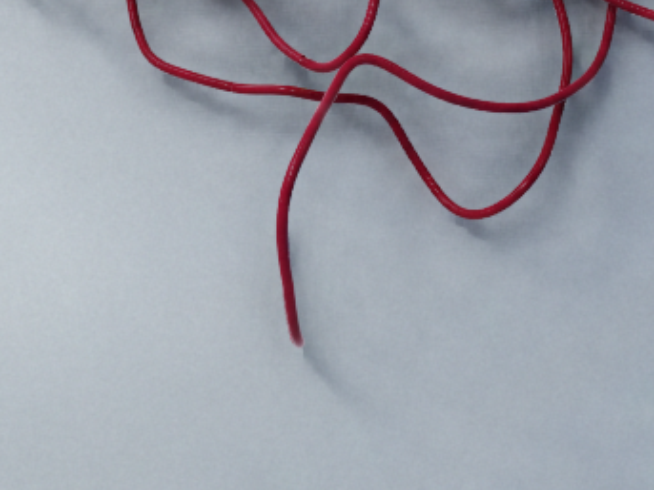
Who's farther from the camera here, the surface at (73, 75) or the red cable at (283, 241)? The surface at (73, 75).
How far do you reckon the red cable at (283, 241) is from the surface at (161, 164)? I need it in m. 0.056 m.
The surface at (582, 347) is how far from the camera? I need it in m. 0.307 m.
